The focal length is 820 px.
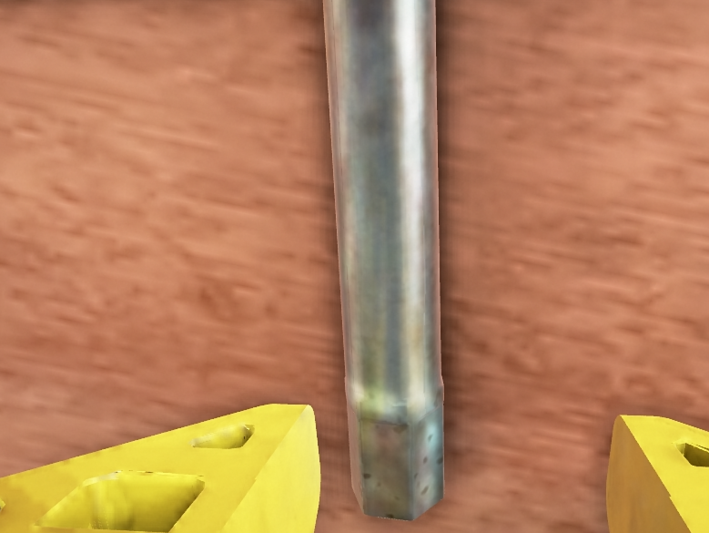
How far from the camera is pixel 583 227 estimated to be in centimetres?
9.9

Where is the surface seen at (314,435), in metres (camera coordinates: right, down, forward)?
(-0.005, 0.020, 0.097)

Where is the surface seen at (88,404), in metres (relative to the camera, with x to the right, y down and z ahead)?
(-0.036, 0.019, 0.114)

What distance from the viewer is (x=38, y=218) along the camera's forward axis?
4.12 inches

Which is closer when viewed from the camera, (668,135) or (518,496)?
(668,135)

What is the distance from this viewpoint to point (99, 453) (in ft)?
0.265

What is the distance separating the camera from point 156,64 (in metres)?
0.096

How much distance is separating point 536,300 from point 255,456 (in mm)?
43

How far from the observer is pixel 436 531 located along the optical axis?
118mm

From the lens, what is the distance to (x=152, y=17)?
9.4cm

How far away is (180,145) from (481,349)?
4.6cm

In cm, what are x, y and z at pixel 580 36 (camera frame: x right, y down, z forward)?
(2.5, -2.6, 9.1)

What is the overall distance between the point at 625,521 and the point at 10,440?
8.2cm

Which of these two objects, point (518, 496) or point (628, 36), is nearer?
point (628, 36)

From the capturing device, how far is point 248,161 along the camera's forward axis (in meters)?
0.100

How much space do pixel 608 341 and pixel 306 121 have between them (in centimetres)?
4.7

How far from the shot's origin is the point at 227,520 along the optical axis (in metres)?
0.067

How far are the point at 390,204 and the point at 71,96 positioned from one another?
41mm

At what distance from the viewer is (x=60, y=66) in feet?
0.319

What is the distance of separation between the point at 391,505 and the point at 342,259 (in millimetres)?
32
